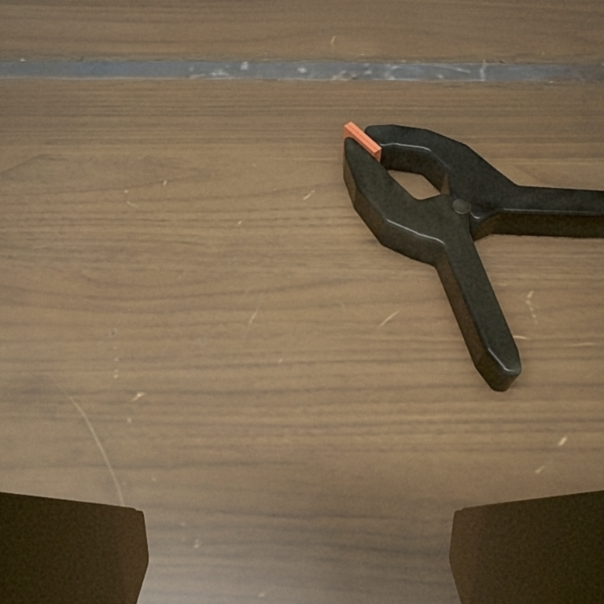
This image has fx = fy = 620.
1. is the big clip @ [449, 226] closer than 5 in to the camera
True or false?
False.
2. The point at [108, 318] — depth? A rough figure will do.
12 in.
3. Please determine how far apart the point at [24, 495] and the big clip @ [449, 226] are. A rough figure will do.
Approximately 11 in.
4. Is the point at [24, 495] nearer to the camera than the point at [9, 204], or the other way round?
Should be the point at [24, 495].
